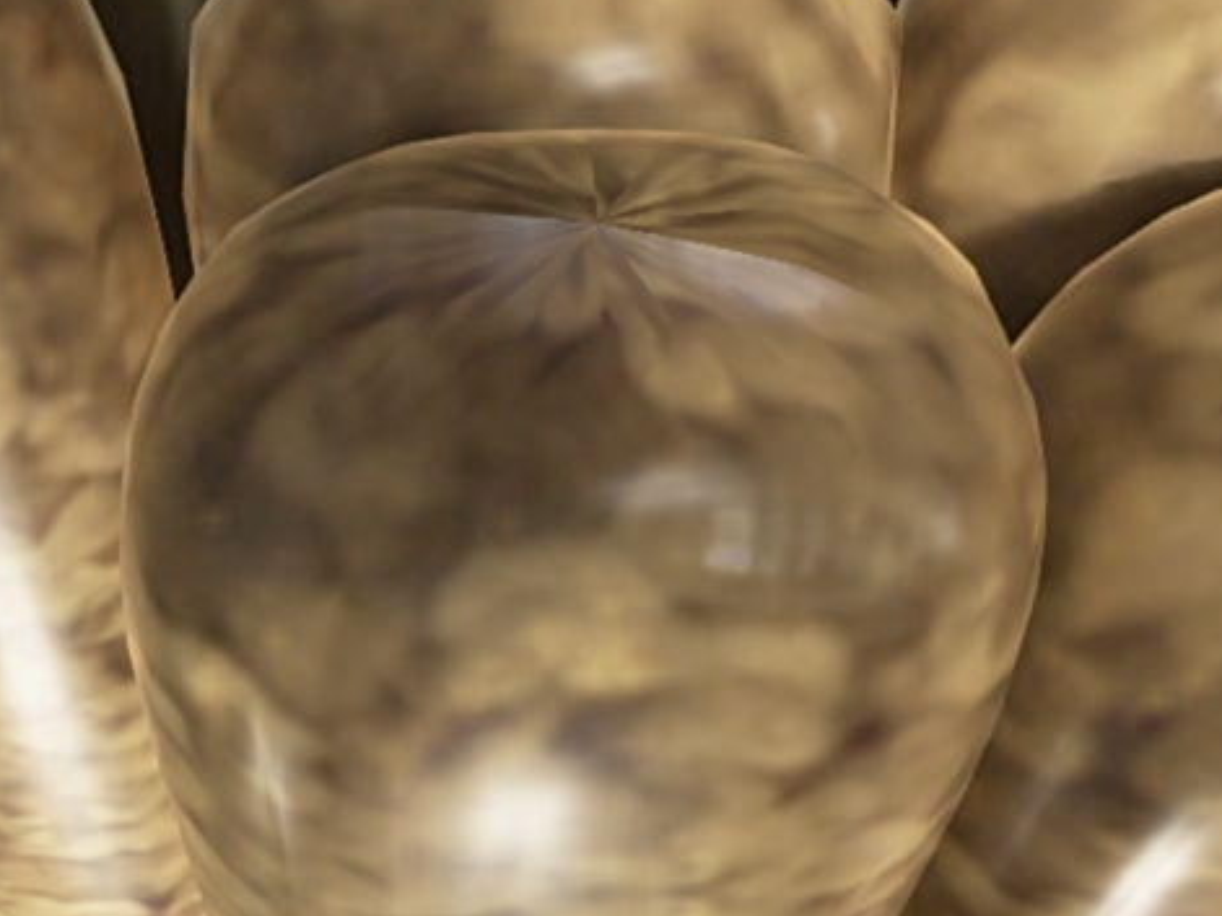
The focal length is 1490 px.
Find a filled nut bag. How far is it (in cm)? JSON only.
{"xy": [585, 450], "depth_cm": 6.0}
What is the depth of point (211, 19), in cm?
9.0
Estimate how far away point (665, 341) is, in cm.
6.1
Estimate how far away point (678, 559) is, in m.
0.061
